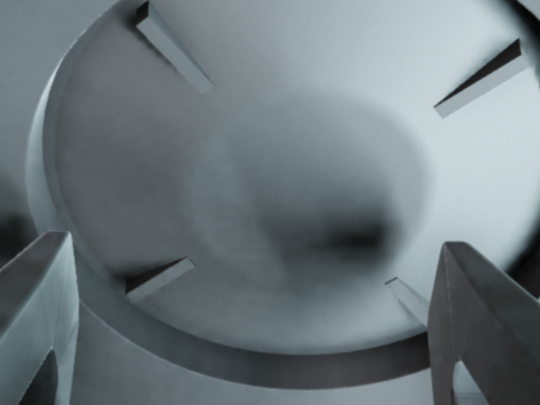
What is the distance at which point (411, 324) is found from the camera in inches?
5.59

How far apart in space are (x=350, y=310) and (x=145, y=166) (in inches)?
1.49

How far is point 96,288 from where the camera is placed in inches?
5.31

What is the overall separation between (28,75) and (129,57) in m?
0.012

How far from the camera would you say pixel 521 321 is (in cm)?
9.1

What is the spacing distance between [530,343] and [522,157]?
1.59 inches

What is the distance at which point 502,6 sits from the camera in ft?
0.361

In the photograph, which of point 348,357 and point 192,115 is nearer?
point 192,115

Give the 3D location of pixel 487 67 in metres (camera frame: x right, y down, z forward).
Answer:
(0.025, -0.016, 0.112)

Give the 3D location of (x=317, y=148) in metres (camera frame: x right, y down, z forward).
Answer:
(0.006, -0.007, 0.117)

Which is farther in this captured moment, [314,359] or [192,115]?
[314,359]

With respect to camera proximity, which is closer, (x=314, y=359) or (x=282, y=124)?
(x=282, y=124)

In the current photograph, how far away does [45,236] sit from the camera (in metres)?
0.110

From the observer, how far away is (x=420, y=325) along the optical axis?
14.2 centimetres

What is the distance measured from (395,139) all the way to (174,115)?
1.06 inches

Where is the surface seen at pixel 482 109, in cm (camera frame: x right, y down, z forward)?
(2.6, -1.1, 11.6)

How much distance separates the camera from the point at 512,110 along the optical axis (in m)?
0.117

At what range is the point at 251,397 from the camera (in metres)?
0.143

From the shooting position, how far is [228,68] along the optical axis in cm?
11.1

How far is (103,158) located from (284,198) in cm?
2.4
